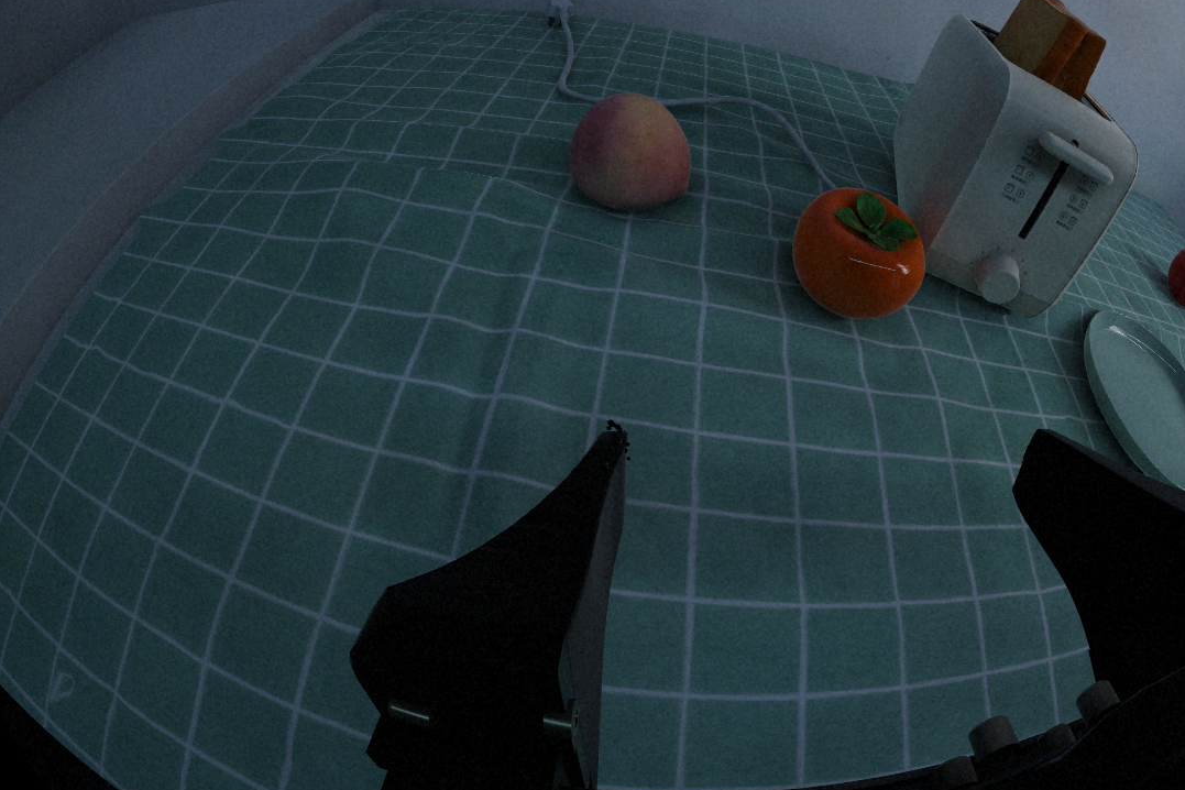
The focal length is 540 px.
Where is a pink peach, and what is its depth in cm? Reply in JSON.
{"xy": [628, 130], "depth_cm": 29.3}
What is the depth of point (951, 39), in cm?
33.5
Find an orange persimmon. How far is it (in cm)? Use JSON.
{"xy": [846, 229], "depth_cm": 28.6}
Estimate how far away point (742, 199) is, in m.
0.367
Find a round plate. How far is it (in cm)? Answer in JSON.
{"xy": [1145, 392], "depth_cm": 31.8}
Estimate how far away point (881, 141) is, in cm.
50.2
